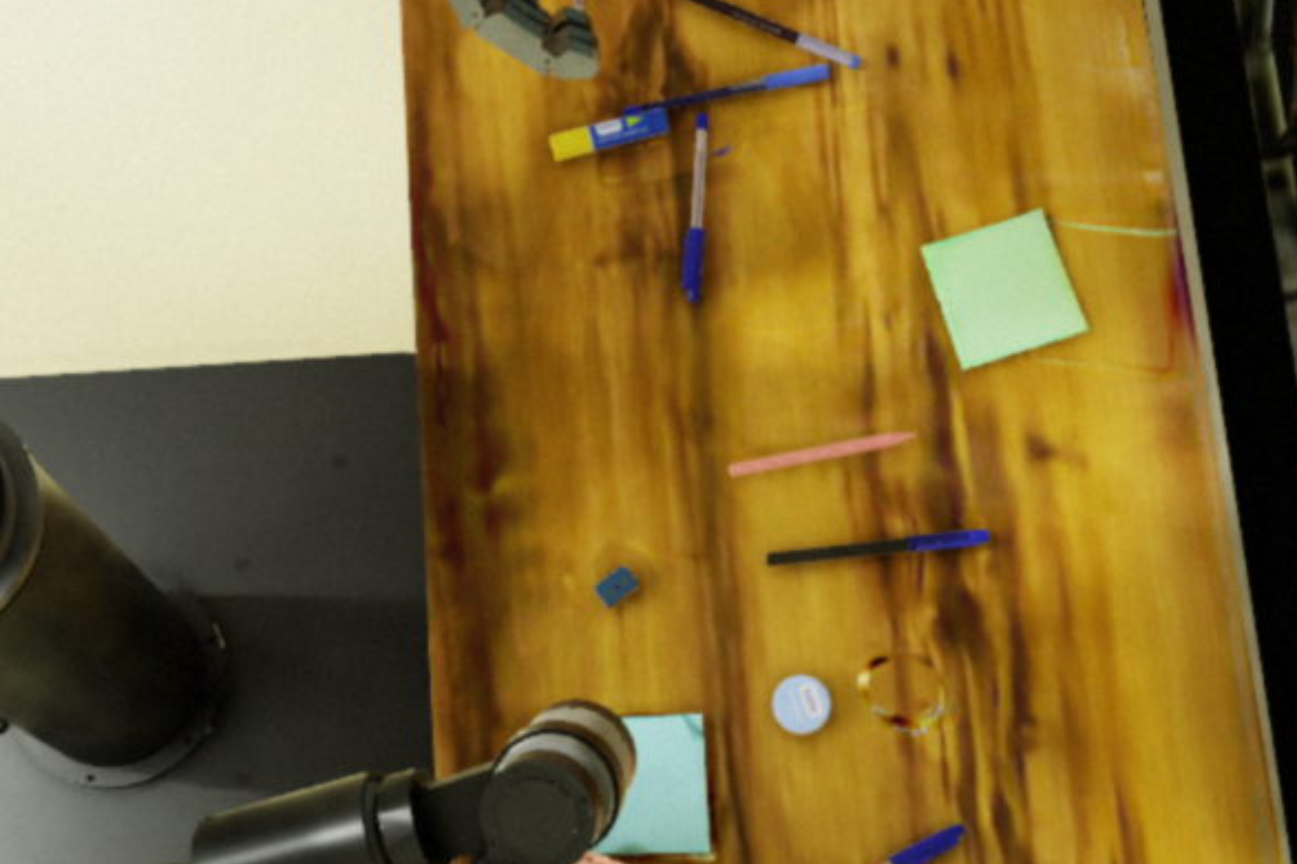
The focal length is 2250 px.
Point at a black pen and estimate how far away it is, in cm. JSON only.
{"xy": [957, 535], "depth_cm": 153.5}
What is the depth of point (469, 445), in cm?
158.3
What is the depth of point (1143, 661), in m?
1.51
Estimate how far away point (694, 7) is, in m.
1.68
